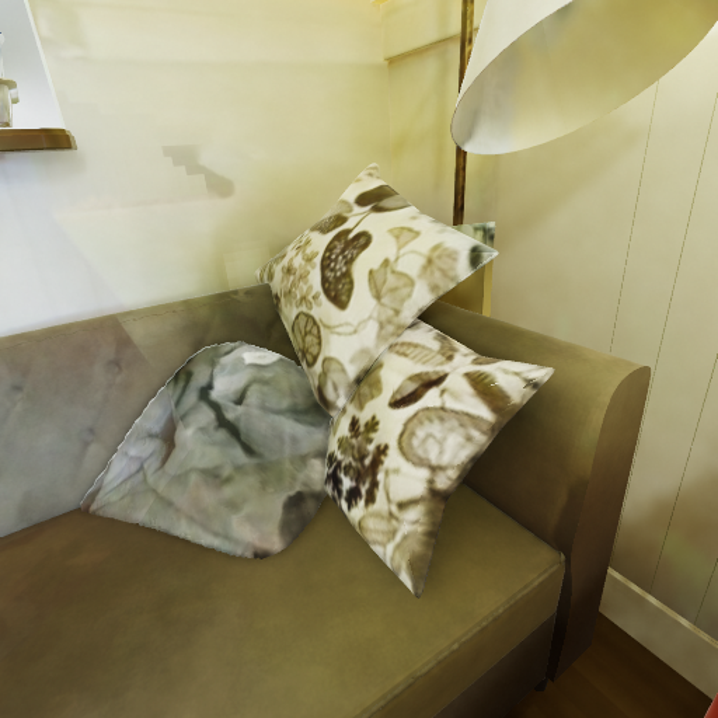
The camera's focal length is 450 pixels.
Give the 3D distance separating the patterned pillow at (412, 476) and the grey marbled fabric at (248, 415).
35.4 cm

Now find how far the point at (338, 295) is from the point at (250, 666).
57.1 cm

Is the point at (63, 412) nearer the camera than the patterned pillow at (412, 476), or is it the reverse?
the patterned pillow at (412, 476)

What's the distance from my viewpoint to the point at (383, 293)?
77.3 cm

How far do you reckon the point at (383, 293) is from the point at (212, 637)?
55.4 cm

